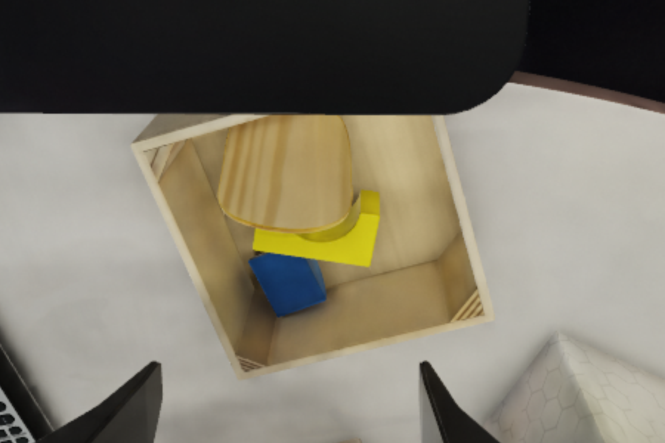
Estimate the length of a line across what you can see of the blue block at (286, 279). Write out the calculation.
True size ≈ 3.2 cm
Edge pixels: (263, 288), (319, 267)
Size in the image = √((319 - 263)² + (288 - 267)²) = 60 px
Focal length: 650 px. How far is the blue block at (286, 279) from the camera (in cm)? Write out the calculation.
Depth = focal length × true size / size in the image = 650 × 3.2 / 60 = 34.7 cm
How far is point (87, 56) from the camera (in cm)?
17.4
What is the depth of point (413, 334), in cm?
31.5
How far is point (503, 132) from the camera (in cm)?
34.0
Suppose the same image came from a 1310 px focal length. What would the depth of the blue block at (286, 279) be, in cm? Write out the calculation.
Depth = focal length × true size / size in the image = 1310 × 3.2 / 60 = 69.9 cm
